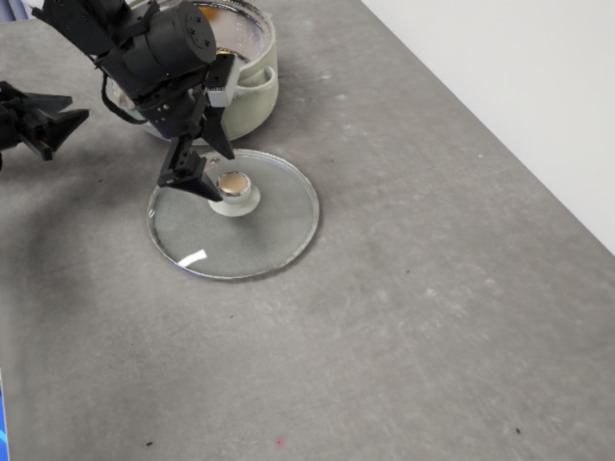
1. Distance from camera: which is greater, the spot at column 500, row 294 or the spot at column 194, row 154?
Between the spot at column 500, row 294 and the spot at column 194, row 154, the more distant from the lens is the spot at column 500, row 294.
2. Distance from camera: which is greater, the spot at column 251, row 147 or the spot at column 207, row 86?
Between the spot at column 251, row 147 and the spot at column 207, row 86, the more distant from the lens is the spot at column 251, row 147.
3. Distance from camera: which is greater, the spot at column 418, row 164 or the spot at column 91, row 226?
Between the spot at column 418, row 164 and the spot at column 91, row 226, the more distant from the lens is the spot at column 418, row 164.
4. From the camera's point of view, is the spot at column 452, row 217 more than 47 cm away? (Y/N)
Y
